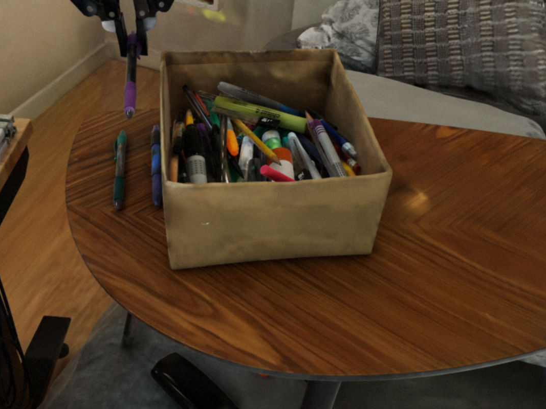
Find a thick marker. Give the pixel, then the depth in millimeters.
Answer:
[198,161], 587 millimeters

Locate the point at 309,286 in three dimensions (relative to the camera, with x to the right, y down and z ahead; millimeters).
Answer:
(34, 77, 554)

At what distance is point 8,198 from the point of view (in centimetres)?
104.2

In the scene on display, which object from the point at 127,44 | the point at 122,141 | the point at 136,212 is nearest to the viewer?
the point at 127,44

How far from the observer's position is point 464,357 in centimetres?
50.6

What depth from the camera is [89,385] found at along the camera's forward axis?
3.297 ft

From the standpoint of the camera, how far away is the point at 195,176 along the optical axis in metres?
0.58

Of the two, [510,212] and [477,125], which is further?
[477,125]

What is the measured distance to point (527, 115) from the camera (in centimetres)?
168.0

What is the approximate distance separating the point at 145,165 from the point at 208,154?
0.10 meters

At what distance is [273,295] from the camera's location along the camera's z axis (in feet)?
1.78

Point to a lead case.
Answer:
(271, 123)

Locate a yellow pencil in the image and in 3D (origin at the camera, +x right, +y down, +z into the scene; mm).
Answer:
[268,151], at (-5, -54, 597)

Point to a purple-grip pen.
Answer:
(130, 110)

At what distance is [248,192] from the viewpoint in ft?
1.64

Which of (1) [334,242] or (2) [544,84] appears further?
(2) [544,84]

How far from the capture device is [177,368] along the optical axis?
3.109 ft

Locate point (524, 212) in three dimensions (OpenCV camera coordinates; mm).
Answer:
(279, 9, 653)

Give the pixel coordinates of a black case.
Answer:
(183, 373)

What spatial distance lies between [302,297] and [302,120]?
0.22m

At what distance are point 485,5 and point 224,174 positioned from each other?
1.21 metres

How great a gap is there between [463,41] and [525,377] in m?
0.90
